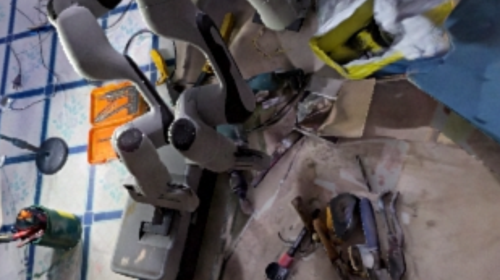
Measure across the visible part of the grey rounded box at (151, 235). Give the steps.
Real span ≈ 19.2 cm
Opposite edges: (141, 279), (158, 210)
Apparent span = √((158 - 141)² + (279 - 210)²) = 71 px
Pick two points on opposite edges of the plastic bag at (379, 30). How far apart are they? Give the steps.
Real span ≈ 35.6 cm
Opposite edges: (311, 37), (443, 25)
Apparent span = √((443 - 311)² + (37 - 25)²) = 133 px
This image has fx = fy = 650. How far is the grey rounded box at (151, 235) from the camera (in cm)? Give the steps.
Depth = focal length · real span / apparent span = 650 · 19.2 / 71 = 175.8 cm
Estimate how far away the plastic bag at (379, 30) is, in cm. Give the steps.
Depth = focal length · real span / apparent span = 650 · 35.6 / 133 = 174.0 cm
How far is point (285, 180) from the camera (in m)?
1.847
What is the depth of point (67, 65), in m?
2.327
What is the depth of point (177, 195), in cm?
166.2
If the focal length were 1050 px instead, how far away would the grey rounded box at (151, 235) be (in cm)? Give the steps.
Depth = focal length · real span / apparent span = 1050 · 19.2 / 71 = 283.9 cm
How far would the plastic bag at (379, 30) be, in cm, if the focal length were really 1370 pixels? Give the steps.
Depth = focal length · real span / apparent span = 1370 · 35.6 / 133 = 366.7 cm
